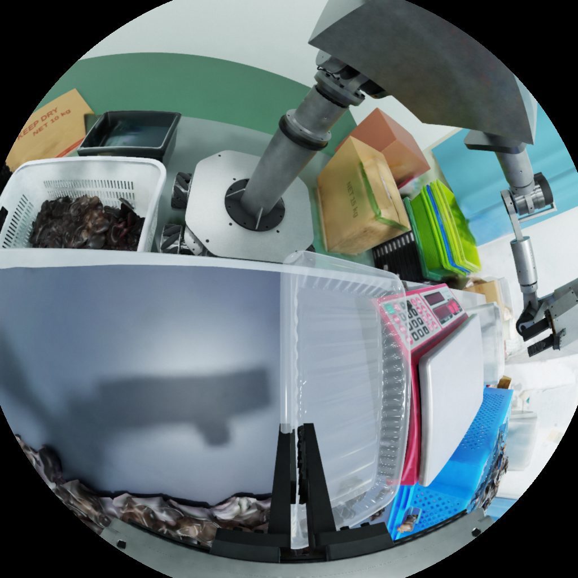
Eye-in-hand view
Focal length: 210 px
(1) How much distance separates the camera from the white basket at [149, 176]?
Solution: 47.0 cm
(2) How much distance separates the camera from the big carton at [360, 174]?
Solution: 101.2 cm
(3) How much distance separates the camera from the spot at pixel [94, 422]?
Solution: 12.3 cm
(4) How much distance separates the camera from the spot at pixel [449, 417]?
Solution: 21.3 cm
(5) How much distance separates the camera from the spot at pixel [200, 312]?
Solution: 20.7 cm
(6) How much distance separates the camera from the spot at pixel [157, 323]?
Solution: 18.5 cm
